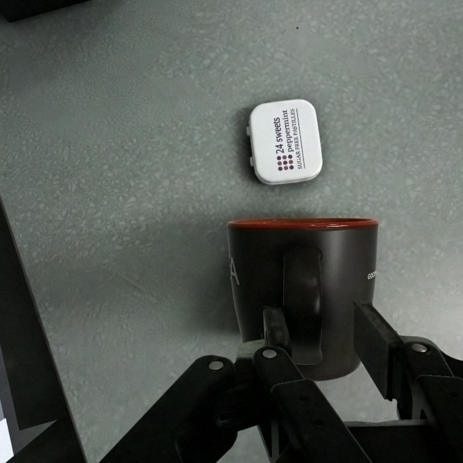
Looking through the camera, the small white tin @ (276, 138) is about 26.2 cm away.
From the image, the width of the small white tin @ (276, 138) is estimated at 4.9 cm.
